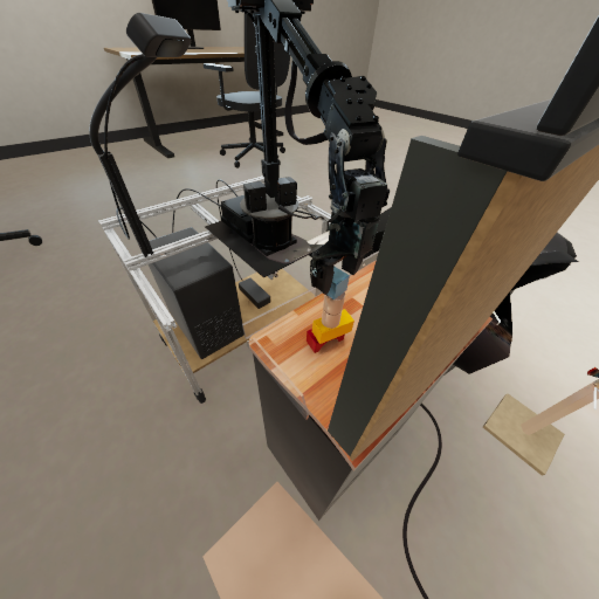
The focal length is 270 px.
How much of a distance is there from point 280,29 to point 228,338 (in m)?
0.742

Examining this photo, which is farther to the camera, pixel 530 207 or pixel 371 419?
pixel 371 419

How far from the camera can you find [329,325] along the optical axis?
0.417 metres

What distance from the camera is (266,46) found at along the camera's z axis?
15.65 inches

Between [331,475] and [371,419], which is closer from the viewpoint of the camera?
[371,419]

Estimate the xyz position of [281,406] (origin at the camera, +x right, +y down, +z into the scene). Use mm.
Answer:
(-33, 194, 494)

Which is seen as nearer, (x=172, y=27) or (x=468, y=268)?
(x=468, y=268)

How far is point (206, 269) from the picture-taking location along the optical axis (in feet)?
2.309

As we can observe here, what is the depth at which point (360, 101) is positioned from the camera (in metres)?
0.250

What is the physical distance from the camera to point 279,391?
0.461 m

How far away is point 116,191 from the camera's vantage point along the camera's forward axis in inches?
19.73

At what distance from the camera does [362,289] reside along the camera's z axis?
0.572 metres

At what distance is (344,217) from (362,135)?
0.078 metres

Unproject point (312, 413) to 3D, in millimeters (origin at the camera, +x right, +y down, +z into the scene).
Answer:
(19, 161, 386)

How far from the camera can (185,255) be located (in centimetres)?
74.3

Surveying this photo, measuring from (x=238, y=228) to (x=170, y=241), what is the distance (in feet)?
0.894

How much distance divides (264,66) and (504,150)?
1.474 feet
